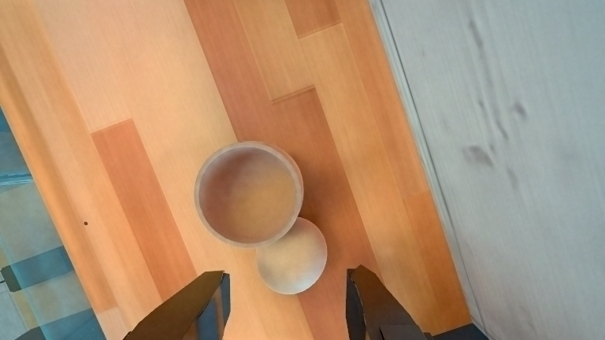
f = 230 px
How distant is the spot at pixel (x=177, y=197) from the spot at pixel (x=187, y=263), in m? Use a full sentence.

The vector from the spot at pixel (x=187, y=263) to the spot at pixel (x=177, y=197) has a length of 0.046 meters.

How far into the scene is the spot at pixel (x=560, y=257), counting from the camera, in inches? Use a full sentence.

The distance from the camera to the spot at pixel (x=560, y=257) is 3.2 inches.

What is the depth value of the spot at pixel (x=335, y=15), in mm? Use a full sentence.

The distance between the lens and the spot at pixel (x=335, y=15) is 148 millimeters.

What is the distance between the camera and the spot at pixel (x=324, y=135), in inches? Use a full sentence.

The spot at pixel (x=324, y=135) is at a depth of 6.0 inches.

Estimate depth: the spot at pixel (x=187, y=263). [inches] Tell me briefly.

The spot at pixel (x=187, y=263) sits 6.3 inches from the camera.

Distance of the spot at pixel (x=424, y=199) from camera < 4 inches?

no

